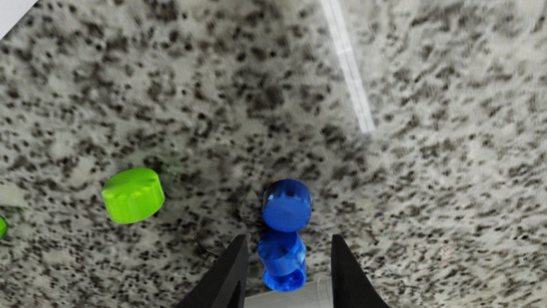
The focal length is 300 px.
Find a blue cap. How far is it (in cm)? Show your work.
Pixel: (293, 195)
Opposite edges: (287, 179), (287, 232)
Apparent span = 232 − 179 = 53 px
Physical span ≈ 2.4 cm
Distance from the camera = focal length × physical span / apparent span = 300 × 2.4 / 53 = 13.6 cm
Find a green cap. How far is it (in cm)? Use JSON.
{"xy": [128, 188], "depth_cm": 11.9}
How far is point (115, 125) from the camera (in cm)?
12.3
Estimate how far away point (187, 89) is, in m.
0.116
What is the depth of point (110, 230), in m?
0.149
